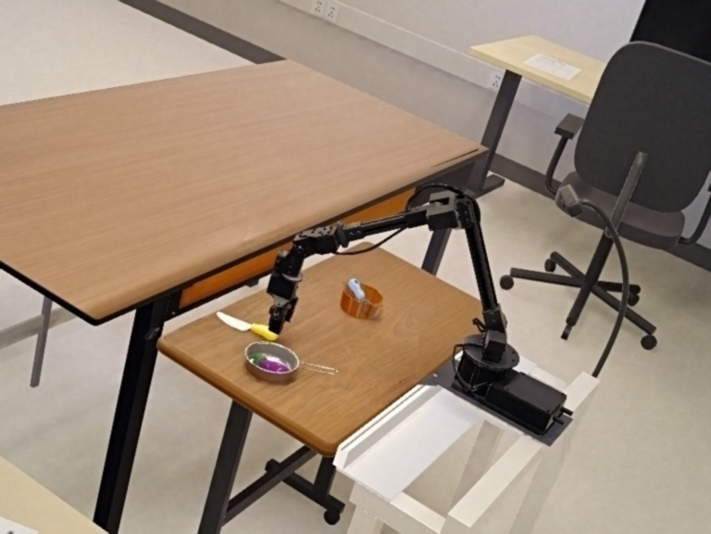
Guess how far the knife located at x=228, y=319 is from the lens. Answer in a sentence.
Measured from the camera, the knife located at x=228, y=319 is 6.4 ft away.

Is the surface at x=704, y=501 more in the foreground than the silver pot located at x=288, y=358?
nope

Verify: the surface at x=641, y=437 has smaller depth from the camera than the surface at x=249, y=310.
nope

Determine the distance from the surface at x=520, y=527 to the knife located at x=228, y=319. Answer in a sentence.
A straight line from the surface at x=520, y=527 to the knife located at x=228, y=319 would be 2.6 ft long.

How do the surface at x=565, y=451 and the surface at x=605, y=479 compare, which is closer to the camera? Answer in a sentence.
Of the surface at x=605, y=479 and the surface at x=565, y=451, the one nearer the lens is the surface at x=565, y=451.

